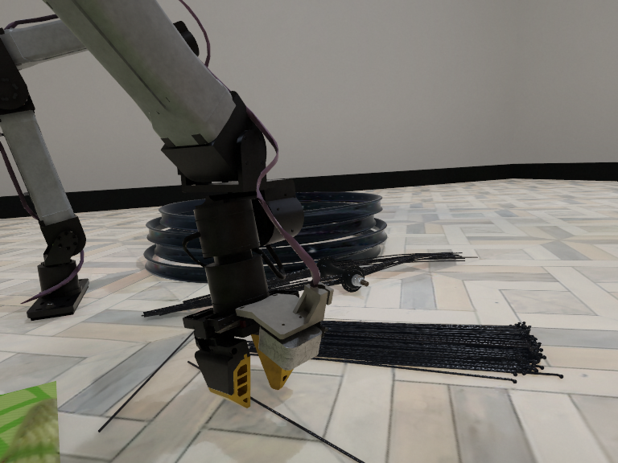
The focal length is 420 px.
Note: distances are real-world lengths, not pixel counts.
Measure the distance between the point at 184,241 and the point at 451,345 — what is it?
328 mm

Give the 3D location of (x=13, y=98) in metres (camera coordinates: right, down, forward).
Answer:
(-0.482, -0.217, 0.683)

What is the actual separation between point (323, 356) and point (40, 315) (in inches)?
19.61

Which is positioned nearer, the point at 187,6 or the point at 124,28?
the point at 124,28

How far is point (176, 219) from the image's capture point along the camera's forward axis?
100.2 centimetres

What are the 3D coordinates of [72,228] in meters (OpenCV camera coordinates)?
(-0.431, -0.005, 0.761)

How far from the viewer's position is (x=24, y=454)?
35.7 cm

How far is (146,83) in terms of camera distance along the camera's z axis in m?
0.316

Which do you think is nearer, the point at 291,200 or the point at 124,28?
the point at 124,28

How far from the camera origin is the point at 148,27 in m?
0.300

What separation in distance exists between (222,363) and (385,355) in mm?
208

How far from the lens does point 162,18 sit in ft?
1.019

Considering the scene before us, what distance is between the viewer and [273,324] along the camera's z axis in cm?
34.8

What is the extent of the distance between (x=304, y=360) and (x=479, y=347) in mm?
245

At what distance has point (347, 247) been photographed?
92.4cm

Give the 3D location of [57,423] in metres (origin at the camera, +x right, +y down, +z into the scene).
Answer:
(-0.244, 0.187, 0.407)

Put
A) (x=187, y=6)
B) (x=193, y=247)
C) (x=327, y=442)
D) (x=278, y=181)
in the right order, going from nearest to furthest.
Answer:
1. (x=327, y=442)
2. (x=278, y=181)
3. (x=187, y=6)
4. (x=193, y=247)

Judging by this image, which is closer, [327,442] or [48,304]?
[327,442]

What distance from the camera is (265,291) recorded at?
411mm

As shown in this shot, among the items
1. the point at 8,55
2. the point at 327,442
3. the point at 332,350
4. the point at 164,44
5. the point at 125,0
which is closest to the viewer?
the point at 125,0

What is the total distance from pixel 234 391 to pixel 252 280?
104 mm

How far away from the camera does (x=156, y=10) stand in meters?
0.306

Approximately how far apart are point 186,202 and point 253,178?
3.281 feet
